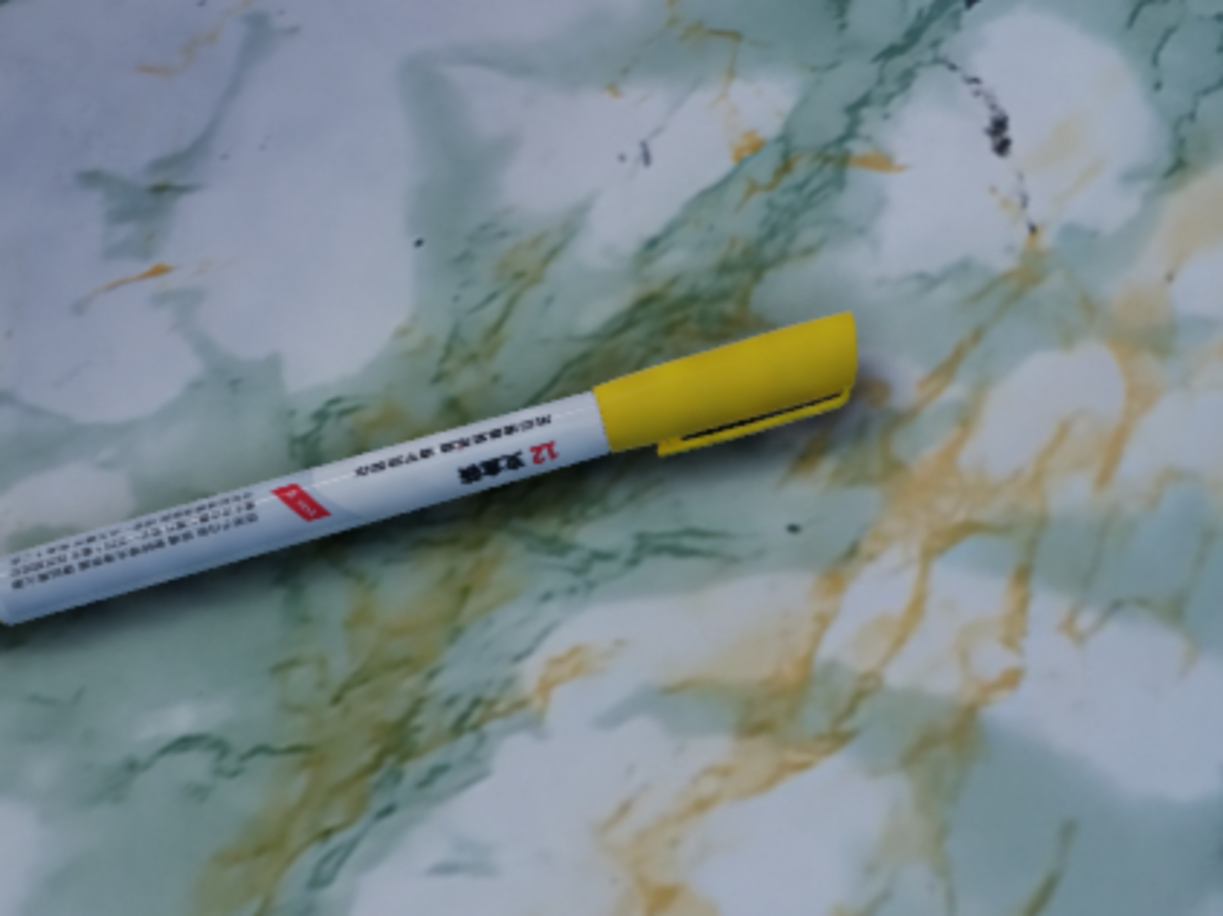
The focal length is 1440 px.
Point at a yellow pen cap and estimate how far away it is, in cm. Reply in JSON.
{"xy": [668, 410], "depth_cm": 21.7}
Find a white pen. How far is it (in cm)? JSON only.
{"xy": [297, 511], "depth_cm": 21.3}
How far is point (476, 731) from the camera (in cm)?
21.3
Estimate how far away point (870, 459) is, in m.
0.228
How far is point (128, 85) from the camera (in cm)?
24.8
